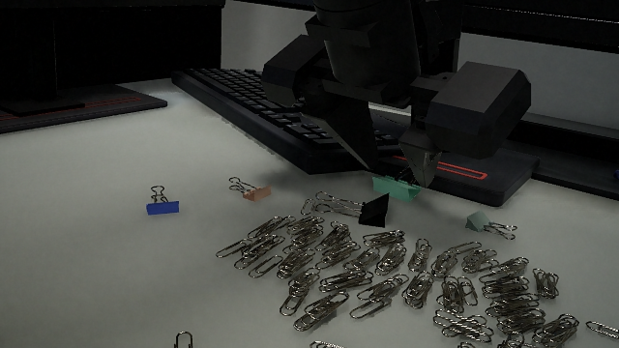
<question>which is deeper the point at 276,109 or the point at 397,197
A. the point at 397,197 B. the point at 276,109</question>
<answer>B. the point at 276,109</answer>
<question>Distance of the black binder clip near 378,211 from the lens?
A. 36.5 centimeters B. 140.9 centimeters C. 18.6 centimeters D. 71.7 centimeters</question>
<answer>A. 36.5 centimeters</answer>
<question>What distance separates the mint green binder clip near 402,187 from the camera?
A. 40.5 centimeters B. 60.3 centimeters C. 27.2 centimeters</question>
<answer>A. 40.5 centimeters</answer>
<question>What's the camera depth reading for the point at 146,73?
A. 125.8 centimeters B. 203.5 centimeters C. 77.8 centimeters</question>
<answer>C. 77.8 centimeters</answer>
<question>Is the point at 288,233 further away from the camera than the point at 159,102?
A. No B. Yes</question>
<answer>A. No</answer>
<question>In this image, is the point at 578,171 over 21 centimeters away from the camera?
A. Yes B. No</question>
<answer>A. Yes</answer>
